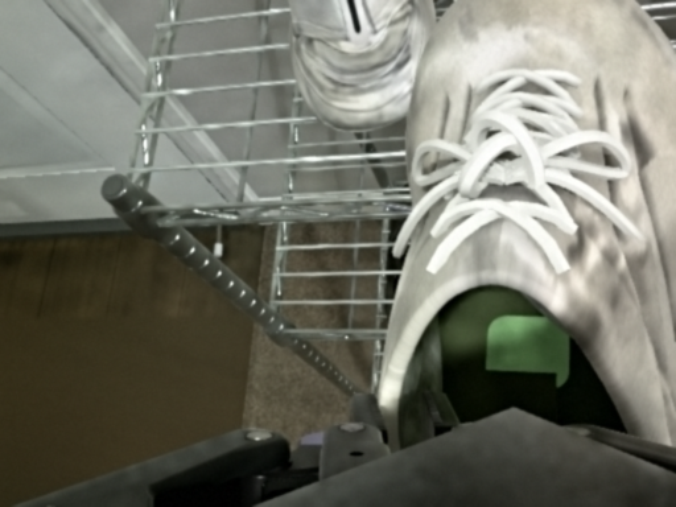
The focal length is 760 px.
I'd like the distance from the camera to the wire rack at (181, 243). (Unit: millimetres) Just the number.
560

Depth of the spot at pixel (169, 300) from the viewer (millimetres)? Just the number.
1491

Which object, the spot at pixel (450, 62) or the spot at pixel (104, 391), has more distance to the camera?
spot at pixel (104, 391)

